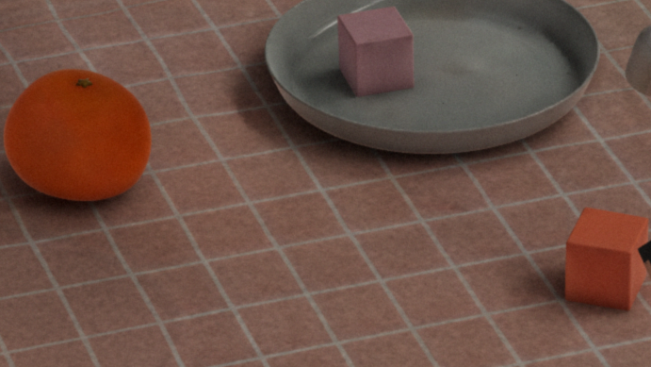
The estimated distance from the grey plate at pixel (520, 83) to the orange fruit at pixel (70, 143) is 0.27m.
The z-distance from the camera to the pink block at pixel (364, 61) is 2.11m.
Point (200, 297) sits 1.96m from the camera.
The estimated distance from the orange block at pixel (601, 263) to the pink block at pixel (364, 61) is 0.24m.
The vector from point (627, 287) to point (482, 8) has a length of 0.31m.
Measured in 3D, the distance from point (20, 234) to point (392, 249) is 0.19m.
